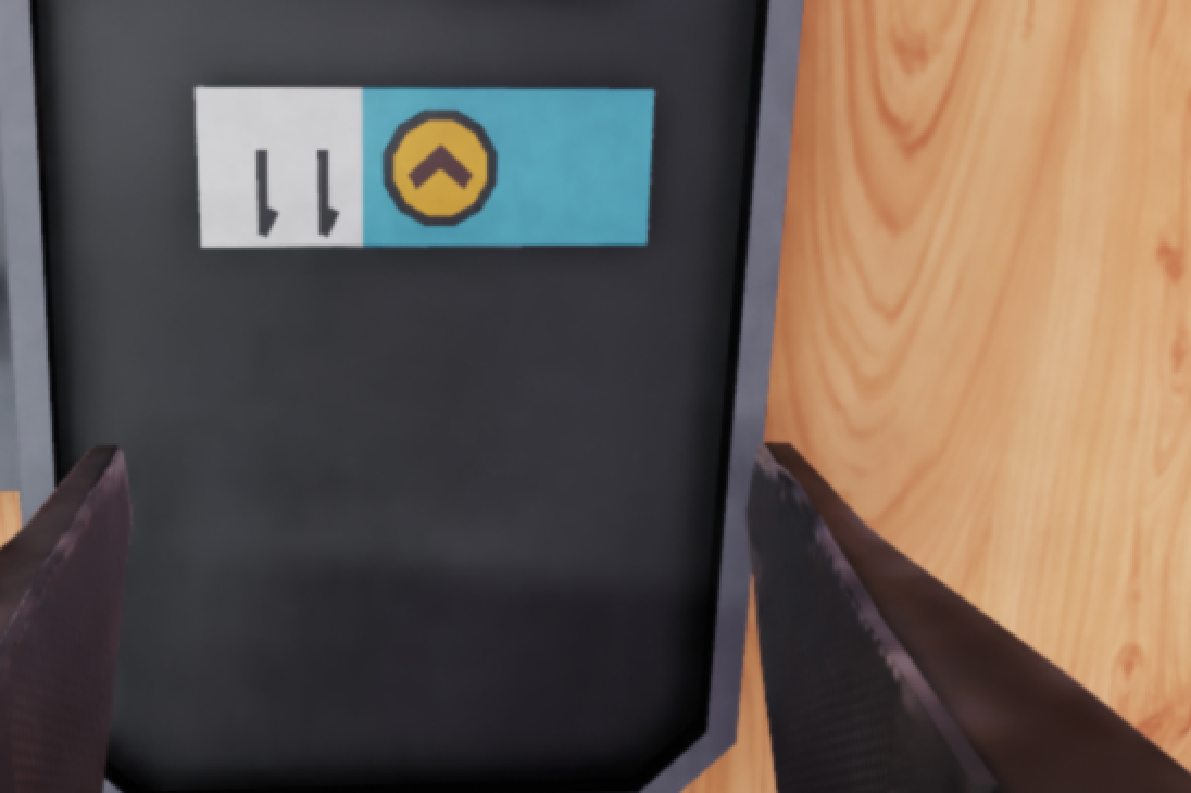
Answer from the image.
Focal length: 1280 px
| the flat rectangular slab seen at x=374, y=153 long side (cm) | 8 |
